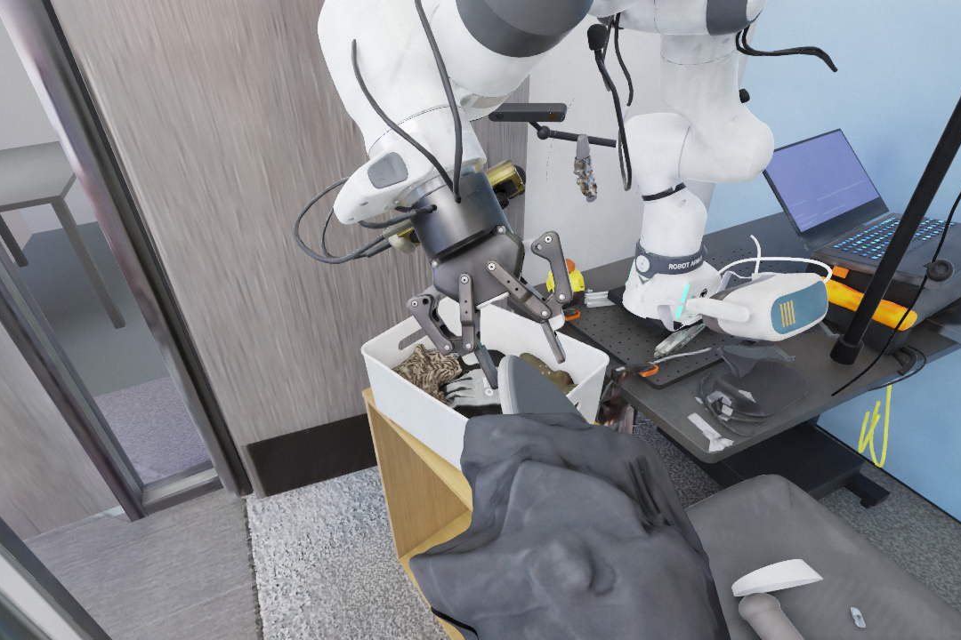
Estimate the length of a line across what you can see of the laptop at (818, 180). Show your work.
Real span ≈ 23.7 cm
Edges: (797, 141), (847, 231)
Span in pixels = √((847 - 797)² + (231 - 141)²) = 103 px
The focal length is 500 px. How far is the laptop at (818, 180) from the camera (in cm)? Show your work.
Distance from the camera = focal length × real span / span in pixels = 500 × 23.7 / 103 = 115.0 cm
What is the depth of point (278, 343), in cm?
140.4
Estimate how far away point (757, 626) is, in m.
0.582
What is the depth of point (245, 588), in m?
1.458
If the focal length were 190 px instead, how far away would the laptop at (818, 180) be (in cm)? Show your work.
Distance from the camera = focal length × real span / span in pixels = 190 × 23.7 / 103 = 43.7 cm
